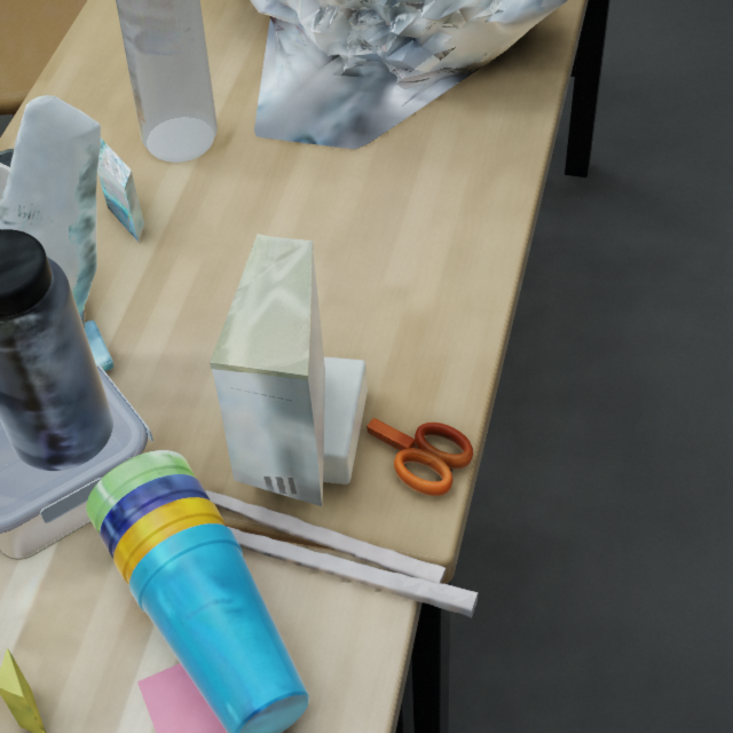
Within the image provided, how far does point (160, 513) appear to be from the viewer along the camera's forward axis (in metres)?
0.982

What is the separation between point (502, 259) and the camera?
126.1 centimetres

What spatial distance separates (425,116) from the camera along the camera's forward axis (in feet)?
4.597

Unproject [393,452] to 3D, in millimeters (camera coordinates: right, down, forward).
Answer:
(24, 76, 1120)

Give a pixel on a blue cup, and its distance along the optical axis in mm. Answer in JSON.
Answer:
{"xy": [207, 582], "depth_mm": 951}

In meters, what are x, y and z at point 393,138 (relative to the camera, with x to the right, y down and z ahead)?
(0.029, -0.248, 1.381)

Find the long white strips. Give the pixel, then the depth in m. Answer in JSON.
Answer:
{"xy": [231, 505], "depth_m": 1.085}

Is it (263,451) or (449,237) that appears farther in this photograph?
(449,237)

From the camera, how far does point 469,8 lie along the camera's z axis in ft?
4.302

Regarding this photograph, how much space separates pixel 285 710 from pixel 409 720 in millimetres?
327

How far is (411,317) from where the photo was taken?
3.997ft

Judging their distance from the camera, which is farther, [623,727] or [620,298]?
[620,298]

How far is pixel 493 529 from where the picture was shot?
7.127ft

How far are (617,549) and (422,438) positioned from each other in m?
1.122

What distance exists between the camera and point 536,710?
6.467ft

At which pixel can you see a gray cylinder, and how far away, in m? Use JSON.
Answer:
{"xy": [174, 32], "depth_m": 1.237}

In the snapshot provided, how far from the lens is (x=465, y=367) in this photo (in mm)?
1178

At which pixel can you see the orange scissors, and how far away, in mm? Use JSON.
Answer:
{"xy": [401, 441], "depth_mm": 1112}

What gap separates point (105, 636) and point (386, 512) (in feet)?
0.825

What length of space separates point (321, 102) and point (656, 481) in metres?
1.090

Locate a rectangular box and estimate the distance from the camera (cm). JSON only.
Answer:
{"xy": [253, 379], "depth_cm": 92.9}

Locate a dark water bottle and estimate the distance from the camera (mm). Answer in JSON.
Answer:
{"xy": [39, 378], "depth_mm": 947}

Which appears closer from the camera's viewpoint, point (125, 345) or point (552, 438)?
point (125, 345)
